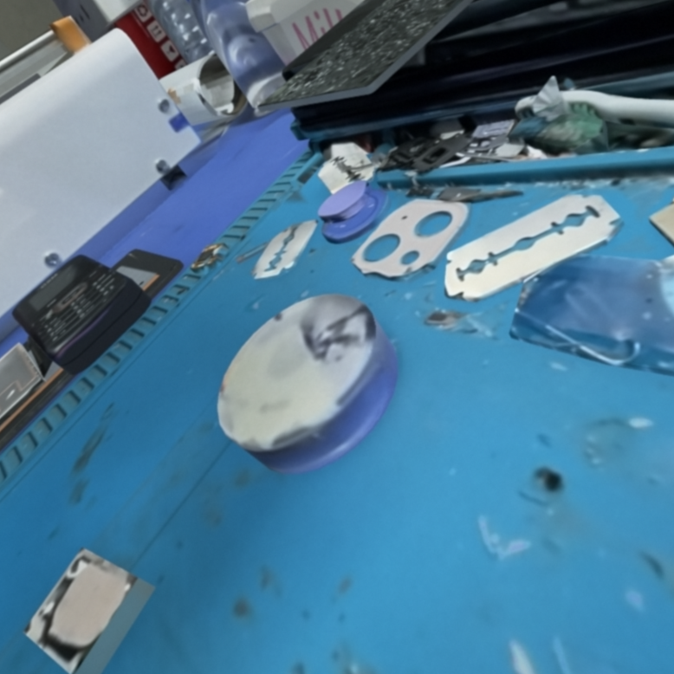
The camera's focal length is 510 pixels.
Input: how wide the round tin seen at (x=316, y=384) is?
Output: 4.2 centimeters.
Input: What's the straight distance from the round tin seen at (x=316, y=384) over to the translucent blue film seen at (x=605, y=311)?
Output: 6.5 centimeters.
